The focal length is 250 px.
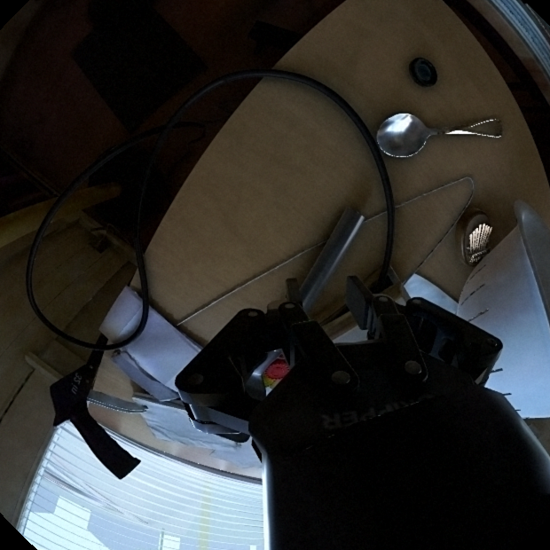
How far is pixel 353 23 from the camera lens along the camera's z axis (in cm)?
13.9

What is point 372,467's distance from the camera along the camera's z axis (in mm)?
31

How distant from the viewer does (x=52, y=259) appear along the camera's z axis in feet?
2.105

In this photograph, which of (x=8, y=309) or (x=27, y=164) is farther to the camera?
(x=27, y=164)

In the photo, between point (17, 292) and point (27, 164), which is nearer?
point (17, 292)

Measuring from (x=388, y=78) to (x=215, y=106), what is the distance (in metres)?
0.810

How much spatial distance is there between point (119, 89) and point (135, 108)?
0.130 m

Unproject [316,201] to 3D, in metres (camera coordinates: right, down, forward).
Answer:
(0.037, -0.066, 0.220)

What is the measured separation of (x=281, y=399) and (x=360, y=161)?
20.7 cm

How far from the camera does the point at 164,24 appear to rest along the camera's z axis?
22.29 inches

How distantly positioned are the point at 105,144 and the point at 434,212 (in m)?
1.136

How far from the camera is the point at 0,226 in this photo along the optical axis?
293 mm

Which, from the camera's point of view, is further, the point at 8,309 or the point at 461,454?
the point at 8,309

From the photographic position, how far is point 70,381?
24.1 centimetres

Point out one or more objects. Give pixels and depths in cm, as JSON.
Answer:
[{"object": "silver metal spoon", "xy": [404, 141], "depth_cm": 19.1}, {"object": "black spatula", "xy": [340, 233], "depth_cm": 21.4}, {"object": "white paper", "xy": [160, 359], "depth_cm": 28.0}, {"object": "mat", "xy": [117, 64], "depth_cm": 62.2}]

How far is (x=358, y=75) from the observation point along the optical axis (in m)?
0.165

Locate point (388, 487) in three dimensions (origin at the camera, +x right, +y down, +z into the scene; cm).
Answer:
(1.7, 3.3, 2.7)

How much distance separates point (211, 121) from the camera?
30.76 inches
